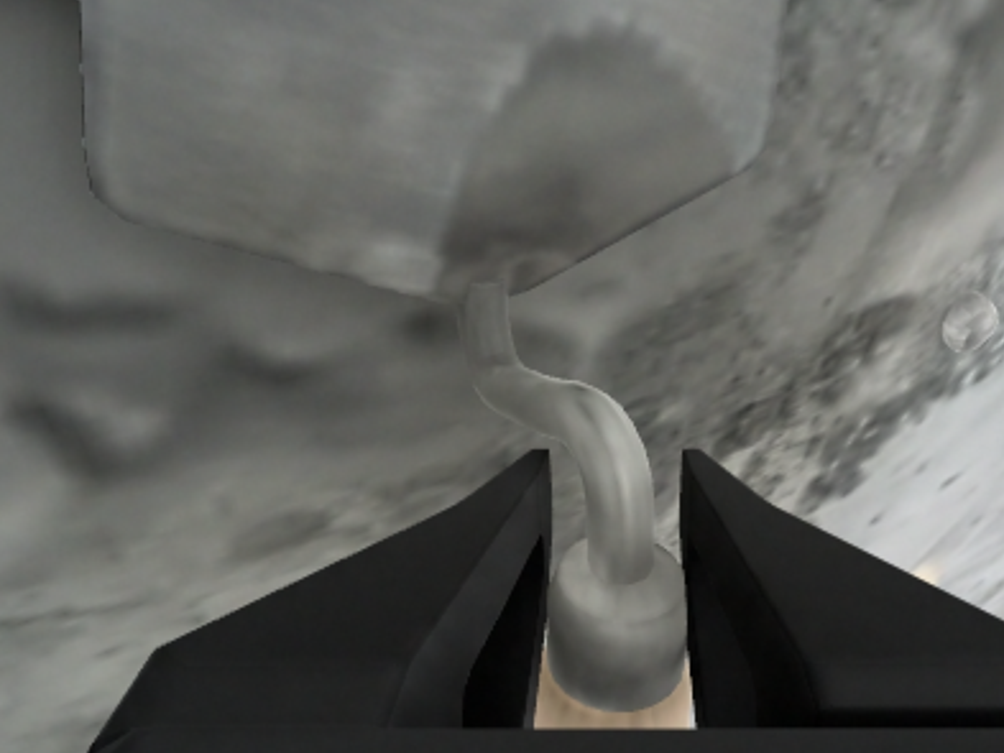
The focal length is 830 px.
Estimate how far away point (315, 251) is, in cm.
13.0
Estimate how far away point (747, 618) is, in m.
0.075
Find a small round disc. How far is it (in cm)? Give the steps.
Pixel: (966, 333)
Endpoints: (947, 344), (991, 301)
Span in the image = sqrt((991 - 947)**2 + (344 - 301)**2) = 62 px
True span ~ 2.0 cm
Depth = focal length * true span / span in the image = 830 * 2.0 / 62 = 26.8 cm
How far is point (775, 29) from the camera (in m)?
0.145
